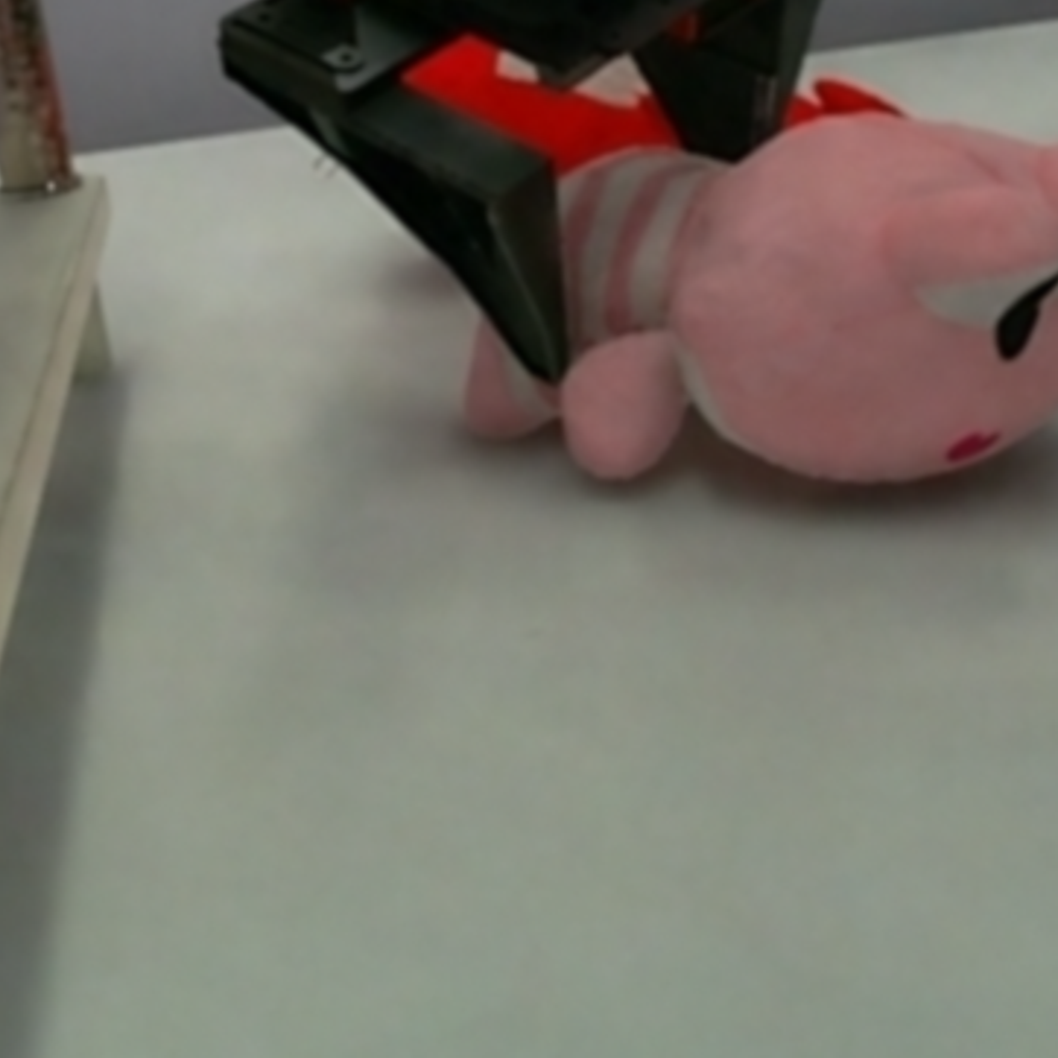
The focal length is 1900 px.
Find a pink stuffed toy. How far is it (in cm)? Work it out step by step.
Location: (857, 232)
Edges: (827, 476), (832, 117)
Span in the image = sqrt((832 - 827)^2 + (476 - 117)^2) = 359 px
Real span: about 8.5 cm
Depth = focal length * real span / span in the image = 1900 * 8.5 / 359 = 45.0 cm
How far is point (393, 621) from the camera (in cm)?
42.5
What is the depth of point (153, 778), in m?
0.369
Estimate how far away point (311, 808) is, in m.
0.350
